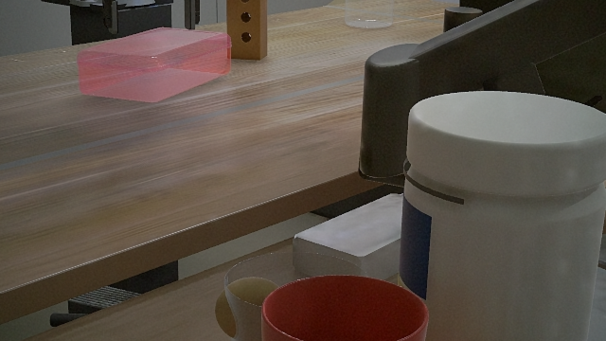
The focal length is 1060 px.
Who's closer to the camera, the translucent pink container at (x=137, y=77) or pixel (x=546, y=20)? Pixel (x=546, y=20).
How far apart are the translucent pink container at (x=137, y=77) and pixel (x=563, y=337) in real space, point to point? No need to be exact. Approximately 81 cm.
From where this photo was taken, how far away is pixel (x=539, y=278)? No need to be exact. Approximately 53 cm.
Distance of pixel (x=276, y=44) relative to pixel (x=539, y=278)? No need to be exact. Approximately 117 cm.
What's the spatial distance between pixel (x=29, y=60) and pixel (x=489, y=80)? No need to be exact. Approximately 93 cm.
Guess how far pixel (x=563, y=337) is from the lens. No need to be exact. Approximately 55 cm.
